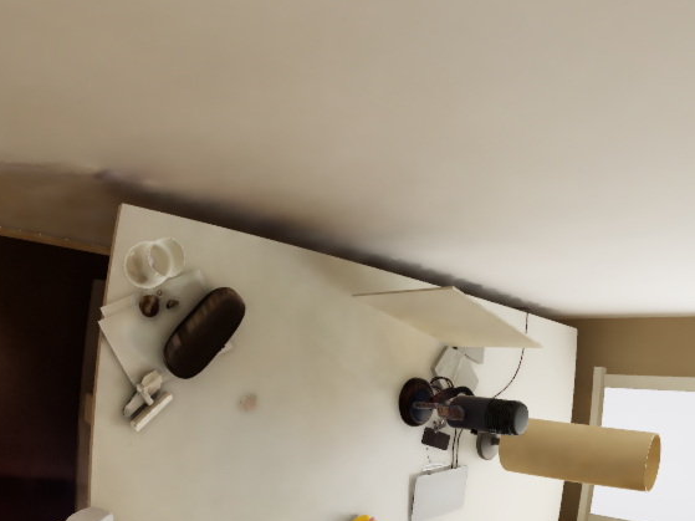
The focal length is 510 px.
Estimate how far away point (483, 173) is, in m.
0.657
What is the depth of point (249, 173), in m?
0.747
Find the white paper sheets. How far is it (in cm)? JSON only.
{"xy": [138, 347], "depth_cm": 76.2}
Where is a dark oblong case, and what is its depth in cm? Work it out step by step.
Pixel: (209, 323)
Edge pixels: (167, 369), (239, 297)
Size in pixels = √((239 − 167)² + (369 − 297)²) = 102 px
Physical size ≈ 16.6 cm
Distance = focal length × physical size ÷ size in pixels = 510 × 16.6 ÷ 102 = 83.0 cm
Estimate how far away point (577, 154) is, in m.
0.551
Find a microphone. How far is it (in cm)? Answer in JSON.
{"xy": [410, 408], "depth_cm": 112.0}
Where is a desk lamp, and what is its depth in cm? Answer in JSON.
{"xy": [589, 460], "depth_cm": 104.0}
